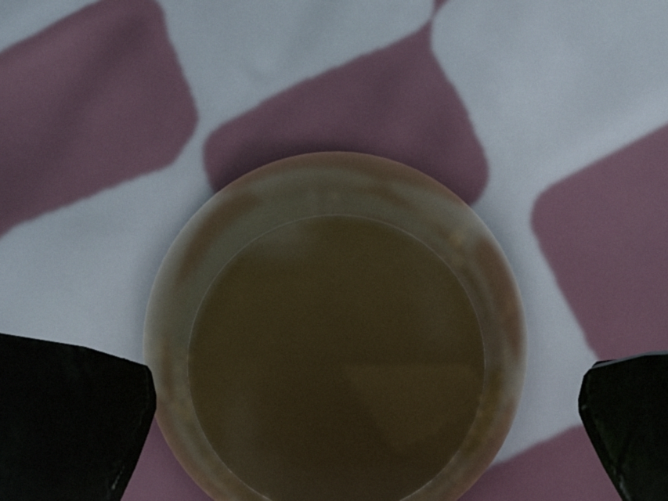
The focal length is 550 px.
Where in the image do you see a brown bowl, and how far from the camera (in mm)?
(378,298), 121 mm

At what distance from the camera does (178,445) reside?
133 mm

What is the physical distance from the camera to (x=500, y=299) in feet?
0.434

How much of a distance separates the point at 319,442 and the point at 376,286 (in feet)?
0.119

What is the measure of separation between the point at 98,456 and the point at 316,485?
5.0 cm

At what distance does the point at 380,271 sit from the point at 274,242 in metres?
0.024

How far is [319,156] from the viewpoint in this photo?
15.6cm

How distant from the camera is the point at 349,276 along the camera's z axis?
0.121 m

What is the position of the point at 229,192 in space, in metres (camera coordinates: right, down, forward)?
(-0.029, -0.016, 0.150)

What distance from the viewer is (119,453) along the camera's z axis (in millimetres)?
95

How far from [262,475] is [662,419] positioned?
0.258ft

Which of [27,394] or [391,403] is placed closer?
[27,394]

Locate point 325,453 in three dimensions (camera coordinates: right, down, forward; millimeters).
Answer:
(-2, 44, 119)

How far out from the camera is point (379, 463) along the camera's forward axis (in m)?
0.119

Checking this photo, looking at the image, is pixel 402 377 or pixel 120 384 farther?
pixel 402 377

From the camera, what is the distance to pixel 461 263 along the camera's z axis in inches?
4.98

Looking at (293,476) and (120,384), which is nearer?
(120,384)

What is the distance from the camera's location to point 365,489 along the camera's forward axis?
0.119 meters
